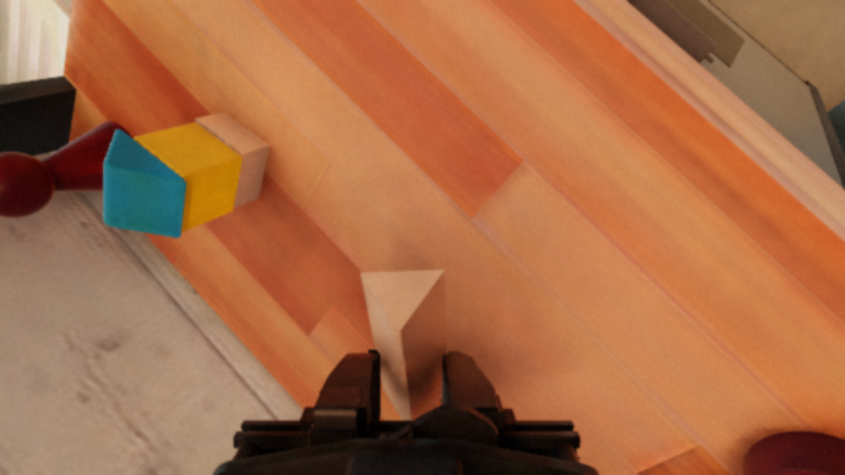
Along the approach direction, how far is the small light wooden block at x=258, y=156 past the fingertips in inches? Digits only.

1.7

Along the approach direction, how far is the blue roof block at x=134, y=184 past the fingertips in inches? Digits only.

0.2

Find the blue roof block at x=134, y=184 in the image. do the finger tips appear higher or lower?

lower

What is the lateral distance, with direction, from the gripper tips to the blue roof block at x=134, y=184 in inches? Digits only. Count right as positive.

-4.0

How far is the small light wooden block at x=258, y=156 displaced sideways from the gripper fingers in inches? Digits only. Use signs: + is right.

-2.6

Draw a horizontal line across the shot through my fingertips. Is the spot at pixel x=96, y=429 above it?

no

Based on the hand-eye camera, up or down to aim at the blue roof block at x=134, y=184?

up

